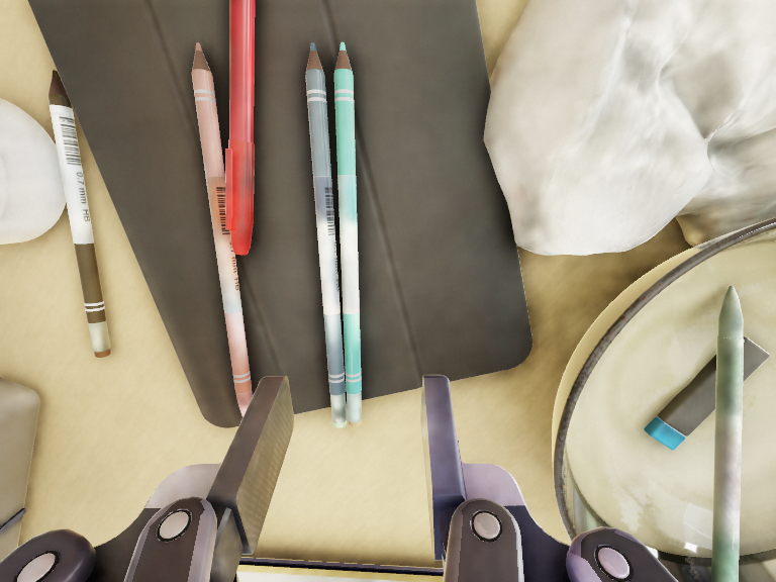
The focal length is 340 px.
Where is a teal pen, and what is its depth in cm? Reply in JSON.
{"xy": [351, 361], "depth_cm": 18.0}
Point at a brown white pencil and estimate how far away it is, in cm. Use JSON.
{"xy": [97, 312], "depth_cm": 19.3}
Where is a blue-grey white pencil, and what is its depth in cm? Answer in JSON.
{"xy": [332, 320], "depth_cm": 17.5}
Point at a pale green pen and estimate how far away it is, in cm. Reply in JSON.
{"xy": [728, 343], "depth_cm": 16.6}
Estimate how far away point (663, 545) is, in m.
0.186
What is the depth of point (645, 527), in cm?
18.8
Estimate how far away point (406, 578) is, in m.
0.218
